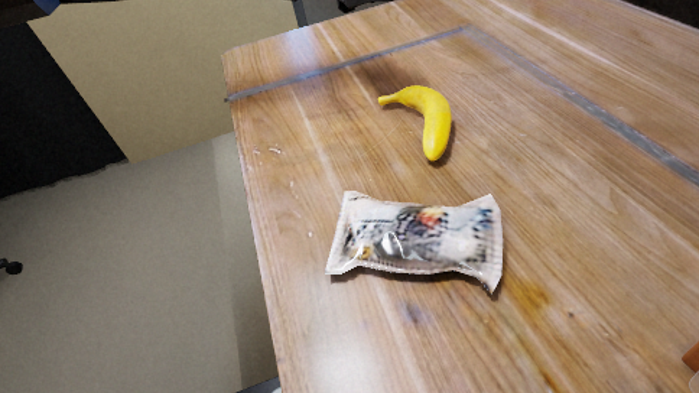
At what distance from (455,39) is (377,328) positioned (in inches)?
22.22

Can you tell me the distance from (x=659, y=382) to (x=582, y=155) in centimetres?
25.8

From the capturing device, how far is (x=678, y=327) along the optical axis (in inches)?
12.38

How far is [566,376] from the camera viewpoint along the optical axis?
0.303 meters

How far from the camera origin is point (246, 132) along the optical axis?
61.4cm

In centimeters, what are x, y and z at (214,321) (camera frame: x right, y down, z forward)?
(-47.9, 44.3, 139.1)

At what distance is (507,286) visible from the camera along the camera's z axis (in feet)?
1.190

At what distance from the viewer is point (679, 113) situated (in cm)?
48.5

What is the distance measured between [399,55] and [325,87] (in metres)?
0.151

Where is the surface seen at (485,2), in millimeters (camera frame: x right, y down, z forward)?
(279, -397, 803)

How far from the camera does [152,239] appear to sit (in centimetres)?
173.1

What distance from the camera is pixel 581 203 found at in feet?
1.362

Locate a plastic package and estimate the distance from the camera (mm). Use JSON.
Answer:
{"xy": [380, 240], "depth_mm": 396}

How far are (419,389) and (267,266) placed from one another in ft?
0.650

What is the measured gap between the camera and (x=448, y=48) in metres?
0.695

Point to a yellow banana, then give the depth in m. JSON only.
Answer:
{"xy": [429, 98], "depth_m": 0.533}

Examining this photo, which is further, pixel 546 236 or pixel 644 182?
pixel 644 182

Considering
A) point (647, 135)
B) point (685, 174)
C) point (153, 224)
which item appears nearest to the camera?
point (685, 174)

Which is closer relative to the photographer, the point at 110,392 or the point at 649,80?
the point at 649,80
